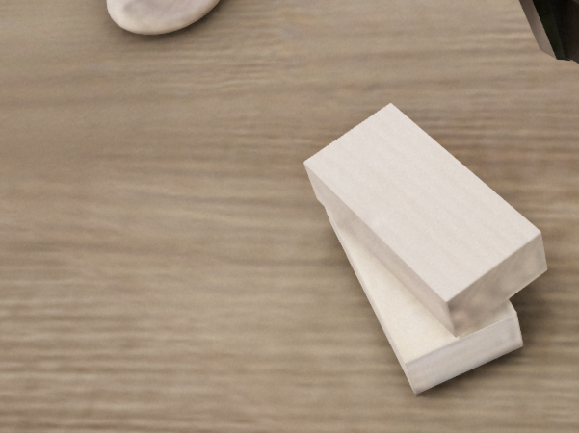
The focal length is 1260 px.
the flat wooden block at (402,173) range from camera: 0.31 m
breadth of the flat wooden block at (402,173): 0.03 m
